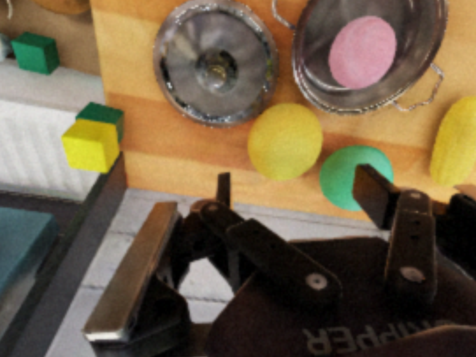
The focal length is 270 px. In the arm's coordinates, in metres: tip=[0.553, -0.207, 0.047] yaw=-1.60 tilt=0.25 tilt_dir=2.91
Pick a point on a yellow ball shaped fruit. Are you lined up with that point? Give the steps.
Yellow ball shaped fruit: pixel (297, 145)
Going straight down, the gripper lands at: (283, 136)
Offset right in the image ≈ 0.011 m
Offset up in the image ≈ -0.006 m
Image right, in the arm's axes = (cos(yaw), sin(yaw)) = (cos(-1.60), sin(-1.60)) = (-0.029, -1.000)
Image up, in the arm's axes = (-sin(yaw), cos(yaw)) = (1.000, -0.029)
Move = offset right × image right + offset up × image up = 0.011 × (-0.029, -1.000) + (-0.006) × (1.000, -0.029) = (-0.006, -0.011) m
New position = tip + move = (0.553, -0.207) + (-0.006, -0.011) = (0.547, -0.218) m
Length of the move = √((-0.006)² + (-0.011)²) = 0.013 m
Lined up (within 0.02 m)? 0.013 < 0.02, so yes
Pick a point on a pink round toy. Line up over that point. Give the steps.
Pink round toy: pixel (352, 58)
Going straight down, the gripper lands at: (283, 136)
Offset right in the image ≈ 0.041 m
Offset up in the image ≈ 0.051 m
Image right, in the arm's axes = (cos(yaw), sin(yaw)) = (cos(-1.60), sin(-1.60)) = (-0.029, -1.000)
Image up, in the arm's axes = (-sin(yaw), cos(yaw)) = (1.000, -0.029)
Move = offset right × image right + offset up × image up = 0.041 × (-0.029, -1.000) + 0.051 × (1.000, -0.029) = (0.050, -0.042) m
New position = tip + move = (0.553, -0.207) + (0.050, -0.042) = (0.603, -0.249) m
Length of the move = √(0.050² + (-0.042)²) = 0.065 m
Already lined up (within 0.02 m)? 0.065 ≥ 0.02, so no
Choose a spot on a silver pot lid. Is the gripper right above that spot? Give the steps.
Silver pot lid: pixel (201, 43)
Going straight down, the gripper lands at: (283, 136)
Offset right in the image ≈ -0.060 m
Offset up in the image ≈ 0.052 m
Image right, in the arm's axes = (cos(yaw), sin(yaw)) = (cos(-1.60), sin(-1.60)) = (-0.029, -1.000)
Image up, in the arm's axes = (-sin(yaw), cos(yaw)) = (1.000, -0.029)
Move = offset right × image right + offset up × image up = -0.060 × (-0.029, -1.000) + 0.052 × (1.000, -0.029) = (0.054, 0.058) m
New position = tip + move = (0.553, -0.207) + (0.054, 0.058) = (0.607, -0.149) m
Length of the move = √(0.054² + 0.058²) = 0.079 m
Lined up (within 0.02 m)? 0.079 ≥ 0.02, so no
